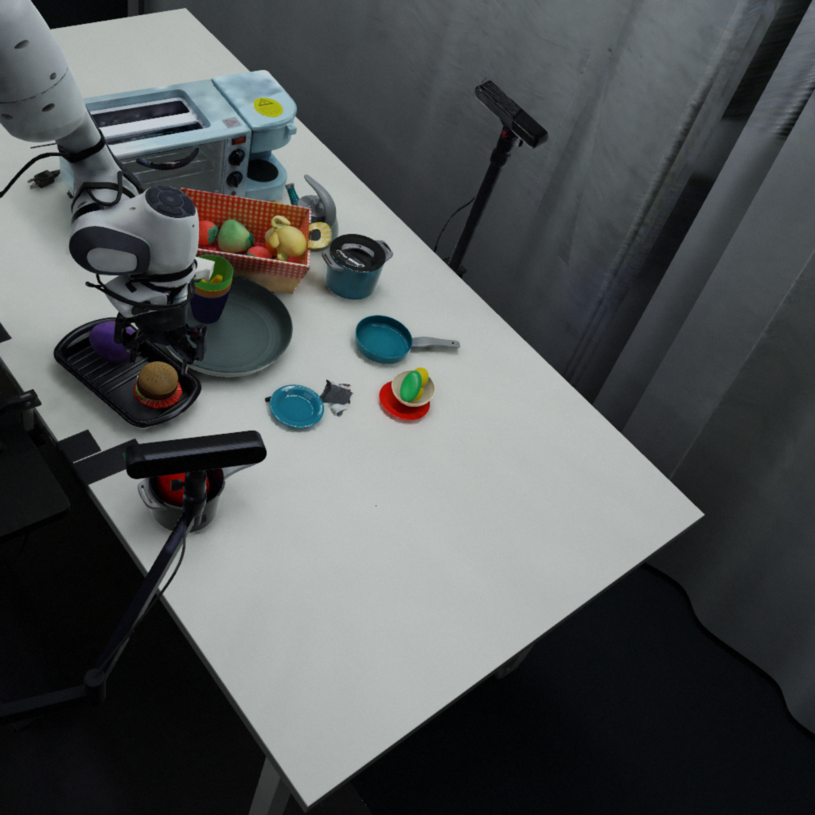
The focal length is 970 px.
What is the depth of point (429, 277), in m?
2.05
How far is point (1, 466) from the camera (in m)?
1.50
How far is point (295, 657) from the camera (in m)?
1.42
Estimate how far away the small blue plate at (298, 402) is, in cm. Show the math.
Physical size: about 9.7 cm
Edges: (270, 406), (323, 406)
Apparent size = 323 - 270 = 53 px
Depth = focal length * physical size / apparent size = 970 * 9.7 / 53 = 177.5 cm
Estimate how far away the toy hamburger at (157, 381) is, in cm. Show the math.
Physical size: about 8.1 cm
Edges: (157, 361), (157, 408)
Apparent size = 408 - 361 = 47 px
Depth = focal length * physical size / apparent size = 970 * 8.1 / 47 = 167.2 cm
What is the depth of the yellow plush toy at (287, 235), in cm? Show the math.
Physical size: about 6.1 cm
Edges: (271, 246), (297, 229)
Apparent size = sqrt((297 - 271)^2 + (246 - 229)^2) = 31 px
Depth = focal length * physical size / apparent size = 970 * 6.1 / 31 = 190.9 cm
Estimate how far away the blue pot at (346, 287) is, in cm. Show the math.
Physical size: about 10.7 cm
Edges: (325, 270), (377, 284)
Apparent size = sqrt((377 - 325)^2 + (284 - 270)^2) = 54 px
Depth = focal length * physical size / apparent size = 970 * 10.7 / 54 = 192.2 cm
